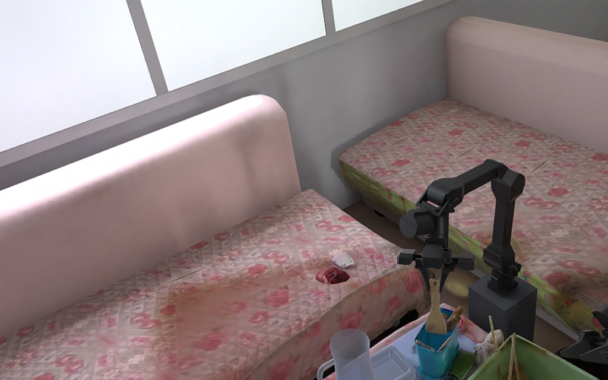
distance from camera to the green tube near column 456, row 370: 1.51 meters.
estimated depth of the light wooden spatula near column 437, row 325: 1.49 meters.
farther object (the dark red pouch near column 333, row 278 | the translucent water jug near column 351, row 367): The dark red pouch.
